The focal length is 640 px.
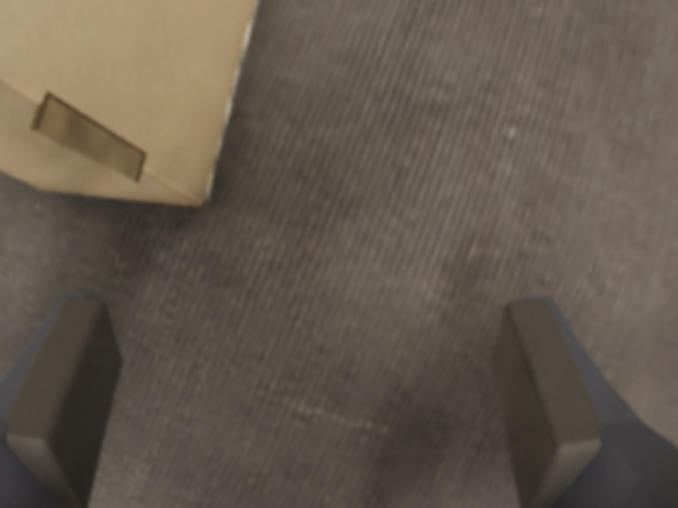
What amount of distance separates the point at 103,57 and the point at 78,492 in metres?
0.081

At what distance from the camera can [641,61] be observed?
0.190 m

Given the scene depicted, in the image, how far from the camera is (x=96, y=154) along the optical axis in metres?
0.104

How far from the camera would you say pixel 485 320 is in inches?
7.18

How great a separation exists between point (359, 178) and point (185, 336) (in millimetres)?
68

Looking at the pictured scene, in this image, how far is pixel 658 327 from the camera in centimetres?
18.3

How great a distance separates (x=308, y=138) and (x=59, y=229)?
3.19 inches

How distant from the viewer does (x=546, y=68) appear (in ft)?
0.620

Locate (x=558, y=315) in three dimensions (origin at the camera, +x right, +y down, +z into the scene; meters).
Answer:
(0.046, 0.014, 0.130)

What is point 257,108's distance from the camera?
0.186m

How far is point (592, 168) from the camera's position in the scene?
0.187m

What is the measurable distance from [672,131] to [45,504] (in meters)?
0.203

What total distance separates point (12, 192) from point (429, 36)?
14.0 cm

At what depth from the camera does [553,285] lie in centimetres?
18.4

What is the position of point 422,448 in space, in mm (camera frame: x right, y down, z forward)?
(24, 57, 179)

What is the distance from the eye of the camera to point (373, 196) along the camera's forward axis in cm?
18.5

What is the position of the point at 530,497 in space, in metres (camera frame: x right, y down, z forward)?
(0.036, 0.047, 0.113)
